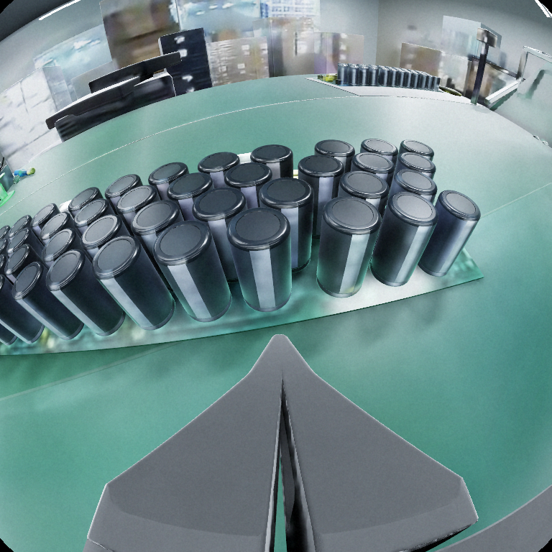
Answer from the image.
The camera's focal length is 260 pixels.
Between the circuit board at (190, 279) and the spot at pixel (140, 430), how far is it? Answer in a sentence.
The straight-line distance between the spot at pixel (140, 430) and the circuit board at (190, 279) is 4.1 in.
Does the spot at pixel (26, 213) appear deeper in the image than the spot at pixel (324, 243)?
Yes
The spot at pixel (80, 230) or the circuit board at (190, 279), which one's closer? Answer in a sentence.
In the comparison between the circuit board at (190, 279) and the spot at pixel (80, 230), the closer to the camera is the circuit board at (190, 279).
Which of the spot at pixel (278, 165) and the spot at pixel (443, 223) is at the greater distance from the camera? Answer in a sentence.
Of the spot at pixel (278, 165) and the spot at pixel (443, 223), the more remote from the camera is the spot at pixel (278, 165).
the depth at the spot at pixel (140, 430)? Answer in a sentence.
The range from the camera to the spot at pixel (140, 430) is 5.2 in.
I want to know how far the spot at pixel (324, 243) is from the spot at pixel (80, 230). Answer in a sentence.
Taking depth into account, the spot at pixel (324, 243) and the spot at pixel (80, 230) are 7.2 in apart.
